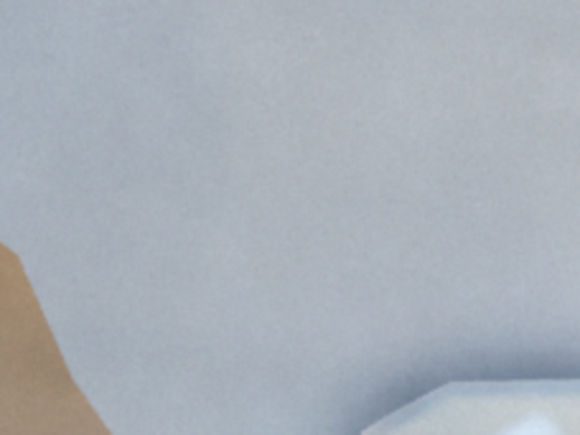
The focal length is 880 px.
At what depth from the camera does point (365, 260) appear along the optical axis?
10.2cm

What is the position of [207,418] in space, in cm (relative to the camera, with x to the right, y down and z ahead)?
(-0.9, 2.3, 10.4)

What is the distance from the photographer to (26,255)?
0.11m

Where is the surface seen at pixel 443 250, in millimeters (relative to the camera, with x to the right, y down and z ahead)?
(18, 4, 101)

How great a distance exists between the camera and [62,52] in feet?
0.36

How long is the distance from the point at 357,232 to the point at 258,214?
12 millimetres

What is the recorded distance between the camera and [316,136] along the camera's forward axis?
10.4cm

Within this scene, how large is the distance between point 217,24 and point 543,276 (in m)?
0.05

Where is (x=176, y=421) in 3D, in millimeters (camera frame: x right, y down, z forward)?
(-12, 23, 105)

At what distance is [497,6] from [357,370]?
0.05m

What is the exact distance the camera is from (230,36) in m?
0.11

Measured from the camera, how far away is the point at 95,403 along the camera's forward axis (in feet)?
0.35

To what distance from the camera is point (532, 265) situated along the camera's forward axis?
99mm

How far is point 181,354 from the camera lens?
105 millimetres

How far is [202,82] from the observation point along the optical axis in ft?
0.35
